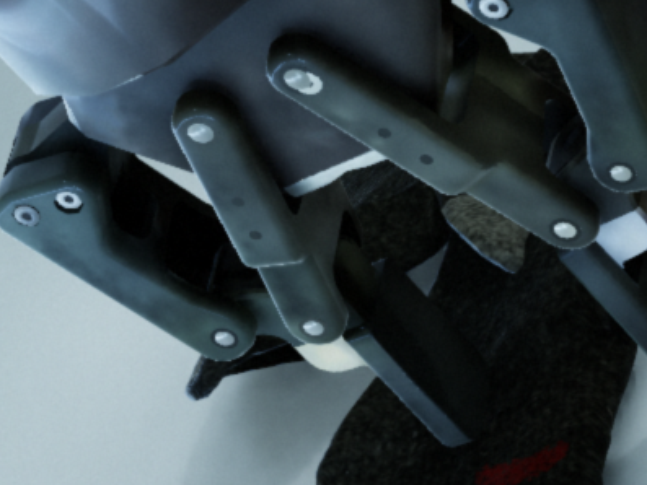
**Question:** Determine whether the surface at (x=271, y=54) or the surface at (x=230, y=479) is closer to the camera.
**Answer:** The surface at (x=271, y=54).

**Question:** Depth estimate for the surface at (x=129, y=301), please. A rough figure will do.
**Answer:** ~28 inches.

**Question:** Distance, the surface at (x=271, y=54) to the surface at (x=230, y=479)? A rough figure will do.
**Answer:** ~7 inches.

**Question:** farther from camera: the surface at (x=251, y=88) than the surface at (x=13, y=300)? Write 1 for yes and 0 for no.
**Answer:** 0

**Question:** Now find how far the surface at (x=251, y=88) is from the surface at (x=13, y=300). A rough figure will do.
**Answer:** ~11 inches.

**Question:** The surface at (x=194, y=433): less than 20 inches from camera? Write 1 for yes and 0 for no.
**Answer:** 0

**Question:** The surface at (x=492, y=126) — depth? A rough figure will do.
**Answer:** ~26 inches.

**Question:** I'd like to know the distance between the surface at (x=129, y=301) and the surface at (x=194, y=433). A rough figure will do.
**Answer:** ~5 inches.

